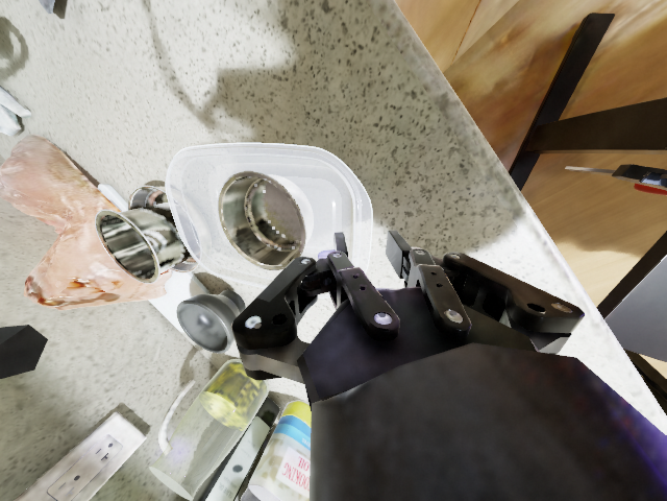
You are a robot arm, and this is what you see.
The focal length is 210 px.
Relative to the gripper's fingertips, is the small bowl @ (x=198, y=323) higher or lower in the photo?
Lower
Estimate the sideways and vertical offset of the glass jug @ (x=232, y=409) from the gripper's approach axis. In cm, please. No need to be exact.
Left: 20 centimetres, then down: 34 centimetres
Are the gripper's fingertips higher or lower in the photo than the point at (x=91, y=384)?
Higher
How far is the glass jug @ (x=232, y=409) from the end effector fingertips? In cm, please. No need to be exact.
40 centimetres
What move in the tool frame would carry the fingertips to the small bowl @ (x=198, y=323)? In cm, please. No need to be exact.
Left: 24 centimetres, then down: 19 centimetres, then forward: 11 centimetres
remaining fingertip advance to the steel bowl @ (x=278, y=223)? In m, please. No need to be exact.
0.10 metres
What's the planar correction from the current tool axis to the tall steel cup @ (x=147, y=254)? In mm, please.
Left: 299 millimetres, then down: 78 millimetres
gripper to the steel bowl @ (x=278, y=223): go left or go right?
Left
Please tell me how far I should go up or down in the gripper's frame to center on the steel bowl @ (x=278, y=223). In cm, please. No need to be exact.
Down: 2 centimetres
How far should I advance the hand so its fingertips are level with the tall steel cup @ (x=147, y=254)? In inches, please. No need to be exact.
6 inches
